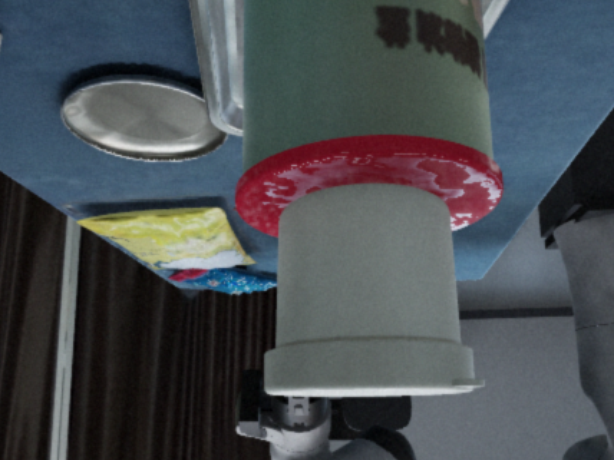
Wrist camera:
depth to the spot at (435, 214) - 144 mm.
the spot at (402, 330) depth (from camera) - 129 mm.
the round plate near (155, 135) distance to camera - 549 mm.
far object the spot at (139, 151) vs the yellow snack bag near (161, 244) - The yellow snack bag near (161, 244).
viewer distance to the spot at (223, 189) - 679 mm.
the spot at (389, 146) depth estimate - 128 mm.
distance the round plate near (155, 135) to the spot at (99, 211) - 236 mm.
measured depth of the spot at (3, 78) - 461 mm.
